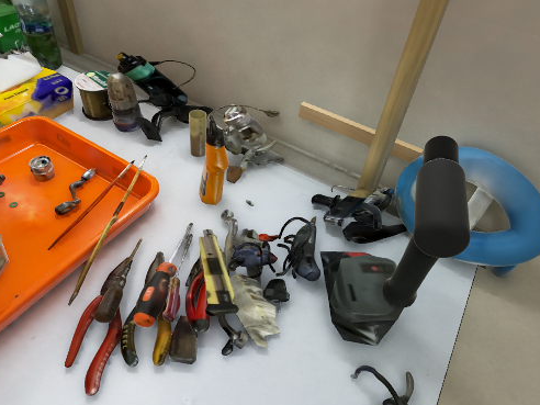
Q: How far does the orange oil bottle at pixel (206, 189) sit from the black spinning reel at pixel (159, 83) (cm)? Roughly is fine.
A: ~23 centimetres
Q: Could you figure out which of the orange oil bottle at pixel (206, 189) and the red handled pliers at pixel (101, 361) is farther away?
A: the orange oil bottle
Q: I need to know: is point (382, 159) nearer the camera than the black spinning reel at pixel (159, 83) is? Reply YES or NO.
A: YES
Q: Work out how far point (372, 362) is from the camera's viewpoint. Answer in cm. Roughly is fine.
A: ~50 centimetres
